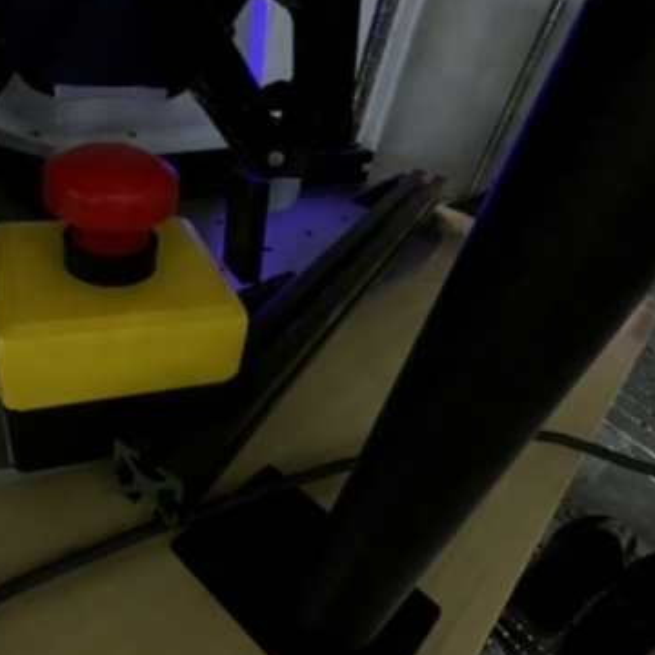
depth check: the emergency stop button @ (84, 332) vs the surface at (448, 166), which is farther
Answer in JSON.
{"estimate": "surface at (448, 166)"}
Can you measure the emergency stop button @ (84, 332) to the surface at (448, 166), in mm? Answer in JSON.
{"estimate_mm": 1088}
please estimate depth for the surface at (151, 508)
Use mm. Answer in JSON.
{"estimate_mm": 161}
Which is nearer to the camera, would you say: the surface at (526, 170) or the surface at (526, 506)? Answer in JSON.
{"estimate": "surface at (526, 170)"}
Which is the more faraway one, the surface at (424, 70) or the surface at (504, 235)? Answer in JSON.
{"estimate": "surface at (424, 70)"}
